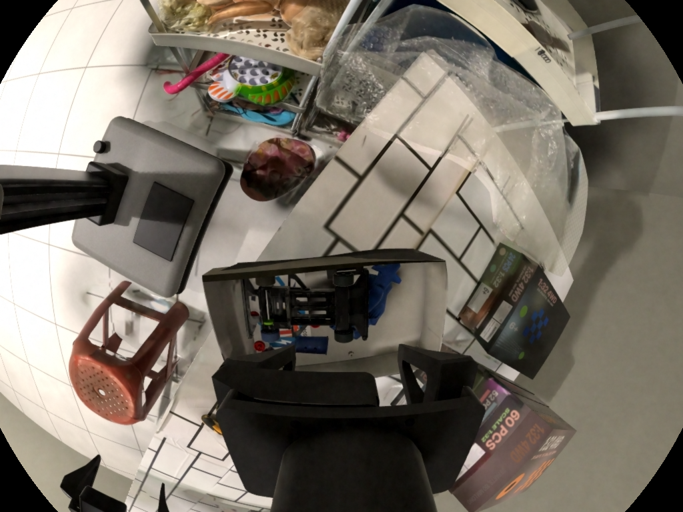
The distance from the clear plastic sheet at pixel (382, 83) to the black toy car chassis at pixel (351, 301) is 24.6 centimeters.
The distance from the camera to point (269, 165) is 81.9 centimeters.
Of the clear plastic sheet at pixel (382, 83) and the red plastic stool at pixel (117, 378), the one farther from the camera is the red plastic stool.
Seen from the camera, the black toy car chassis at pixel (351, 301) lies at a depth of 27.8 centimeters.
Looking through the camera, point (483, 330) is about 32.4 centimeters away.
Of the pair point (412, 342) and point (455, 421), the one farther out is point (412, 342).
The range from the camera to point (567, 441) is 22.8 centimeters.
